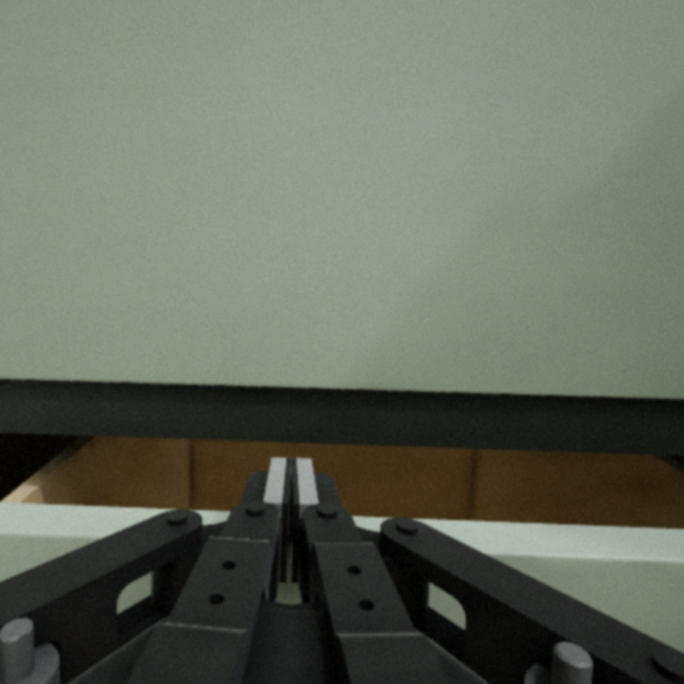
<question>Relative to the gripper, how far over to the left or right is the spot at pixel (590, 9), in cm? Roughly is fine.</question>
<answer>Maybe 12 cm to the right.</answer>
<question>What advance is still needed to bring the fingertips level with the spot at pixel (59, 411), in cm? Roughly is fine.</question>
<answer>Roughly 7 cm.</answer>
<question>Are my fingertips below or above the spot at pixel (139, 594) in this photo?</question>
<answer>In the photo, the fingertips are above the spot at pixel (139, 594).</answer>
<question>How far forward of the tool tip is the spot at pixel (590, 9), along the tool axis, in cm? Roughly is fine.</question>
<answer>About 5 cm along the axis.</answer>
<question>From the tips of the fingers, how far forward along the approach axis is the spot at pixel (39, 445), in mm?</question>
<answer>142 mm from the fingertips.</answer>
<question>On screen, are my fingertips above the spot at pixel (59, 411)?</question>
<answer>No.</answer>
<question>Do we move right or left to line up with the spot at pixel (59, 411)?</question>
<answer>I'd say left.</answer>
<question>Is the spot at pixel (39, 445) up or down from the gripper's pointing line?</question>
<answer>Move the gripper down.</answer>
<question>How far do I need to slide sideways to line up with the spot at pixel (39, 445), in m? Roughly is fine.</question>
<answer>Looks like 0.17 m to the left.</answer>
